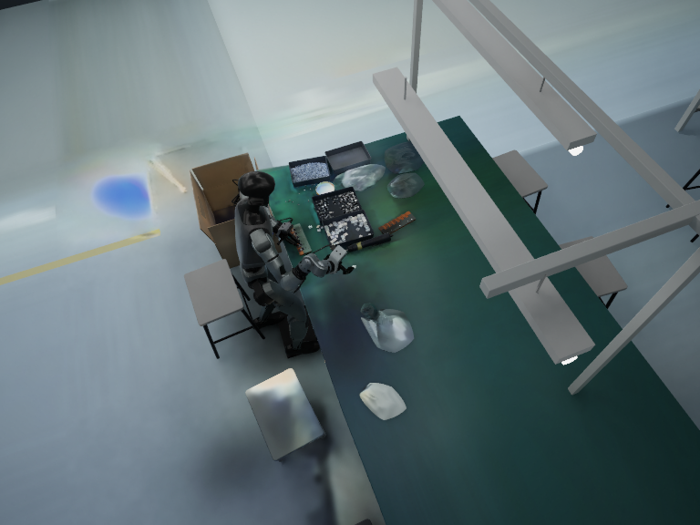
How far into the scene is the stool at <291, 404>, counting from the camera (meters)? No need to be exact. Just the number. 2.2
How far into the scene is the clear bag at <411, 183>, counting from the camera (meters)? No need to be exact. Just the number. 2.5
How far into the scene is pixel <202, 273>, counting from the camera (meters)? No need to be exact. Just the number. 2.7
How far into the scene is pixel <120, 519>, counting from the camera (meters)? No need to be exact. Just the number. 2.4
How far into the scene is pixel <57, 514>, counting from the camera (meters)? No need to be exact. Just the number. 2.4
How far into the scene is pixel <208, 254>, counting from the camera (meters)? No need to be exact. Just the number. 3.3
